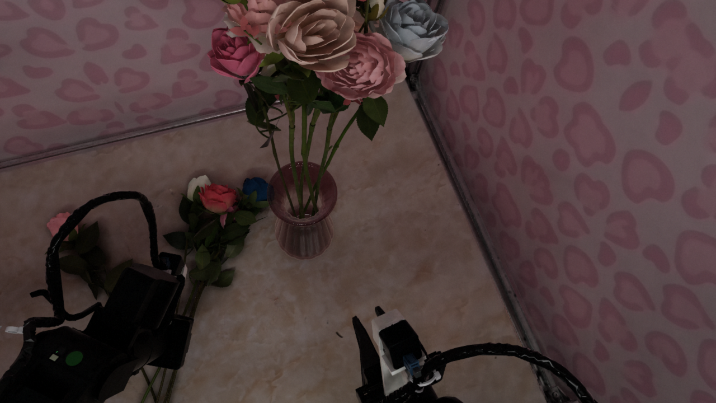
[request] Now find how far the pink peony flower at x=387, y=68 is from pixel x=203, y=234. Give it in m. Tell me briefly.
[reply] That's roughly 0.489 m.
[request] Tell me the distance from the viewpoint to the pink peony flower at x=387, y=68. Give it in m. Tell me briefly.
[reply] Somewhere near 0.386 m.
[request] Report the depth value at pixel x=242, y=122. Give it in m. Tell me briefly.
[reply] The depth is 0.895 m.
